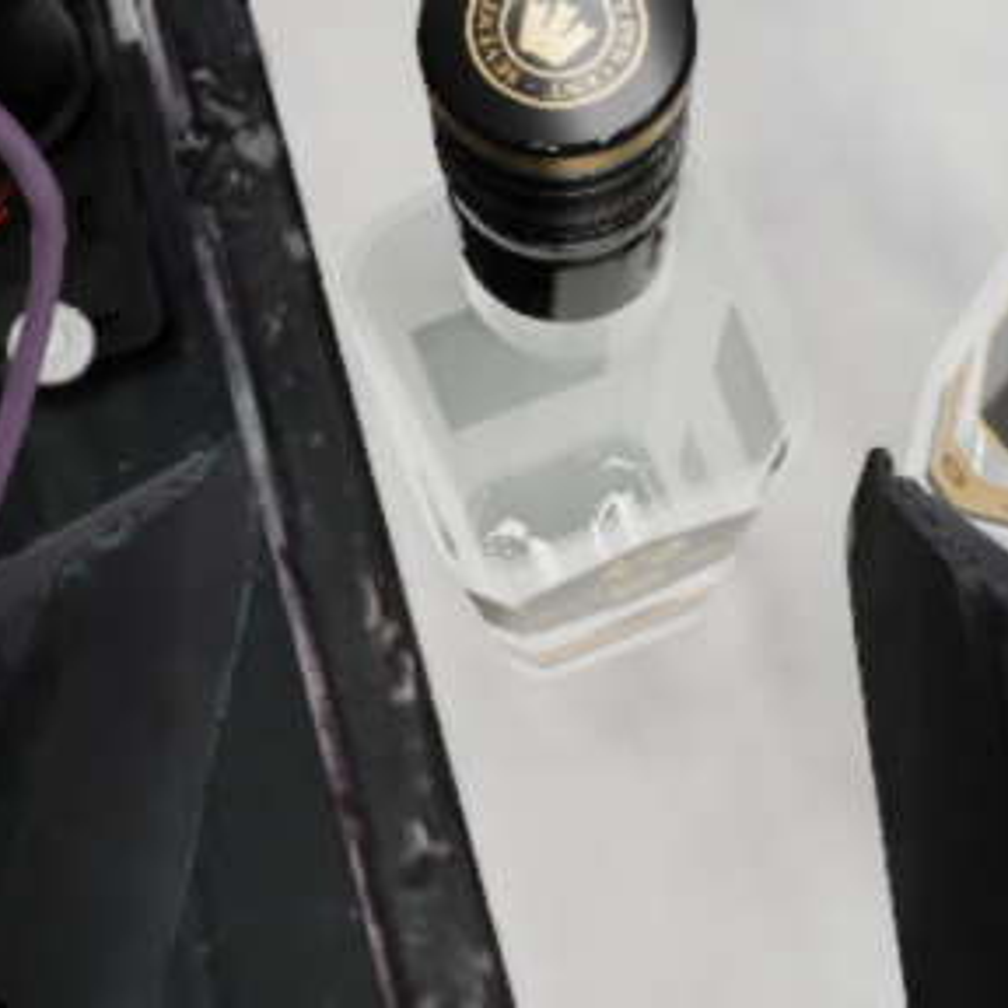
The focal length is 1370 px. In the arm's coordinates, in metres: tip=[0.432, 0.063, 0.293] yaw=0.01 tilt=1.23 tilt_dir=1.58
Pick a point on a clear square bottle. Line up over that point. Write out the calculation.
Clear square bottle: at (530, 463)
Where the gripper would land: (581, 692)
Gap right in the picture ≈ -0.006 m
Gap up in the picture ≈ 0.015 m
Picture right, in the arm's axes = (cos(yaw), sin(yaw)) = (cos(0.01), sin(0.01)) = (1.000, 0.010)
Picture up, in the arm's axes = (-sin(yaw), cos(yaw)) = (-0.010, 1.000)
Move = gap right · picture right + gap up · picture up = -0.006 · (1.000, 0.010) + 0.015 · (-0.010, 1.000) = (-0.006, 0.015) m
Target = tip + move = (0.432, 0.063) + (-0.006, 0.015) = (0.426, 0.078) m
Distance to move = √((-0.006)² + 0.015²) = 0.016 m
Lined up before moving (within 0.02 m)? 0.016 < 0.02, so yes
